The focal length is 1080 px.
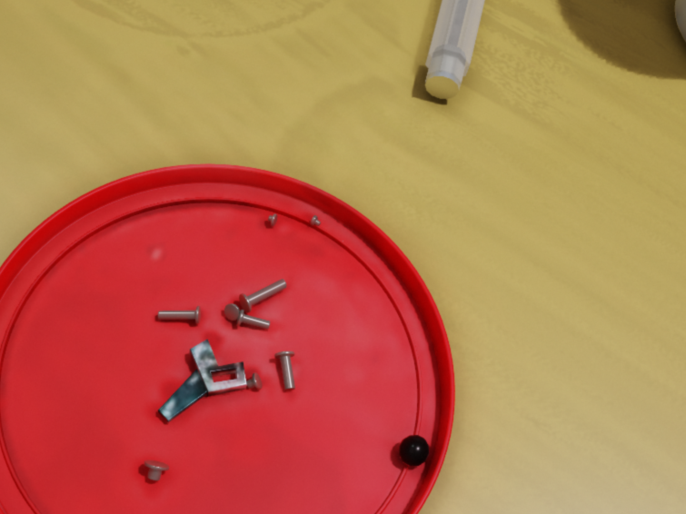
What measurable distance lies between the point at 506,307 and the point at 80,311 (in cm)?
11.4

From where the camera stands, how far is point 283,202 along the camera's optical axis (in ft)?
0.98

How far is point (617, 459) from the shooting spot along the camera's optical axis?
0.916 ft

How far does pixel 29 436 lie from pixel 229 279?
65 mm

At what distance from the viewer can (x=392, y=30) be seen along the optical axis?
0.34 meters

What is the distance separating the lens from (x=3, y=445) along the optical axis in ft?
0.84

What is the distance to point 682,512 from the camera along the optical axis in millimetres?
275

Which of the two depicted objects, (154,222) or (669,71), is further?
(669,71)

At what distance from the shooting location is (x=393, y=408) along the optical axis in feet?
0.90

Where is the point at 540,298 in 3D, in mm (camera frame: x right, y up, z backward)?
(55, -11, -299)

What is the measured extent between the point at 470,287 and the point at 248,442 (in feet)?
0.25

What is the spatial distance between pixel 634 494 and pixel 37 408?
0.15m

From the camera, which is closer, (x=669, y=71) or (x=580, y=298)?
(x=580, y=298)

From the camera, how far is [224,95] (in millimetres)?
318

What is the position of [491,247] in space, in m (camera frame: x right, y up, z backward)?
(0.042, 0.003, -0.305)

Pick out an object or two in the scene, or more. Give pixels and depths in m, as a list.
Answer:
- screw (263, 293): 0.281 m
- clear handled tester screwdriver (443, 60): 0.320 m

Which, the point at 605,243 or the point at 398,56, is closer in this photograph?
the point at 605,243

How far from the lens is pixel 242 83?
321 mm
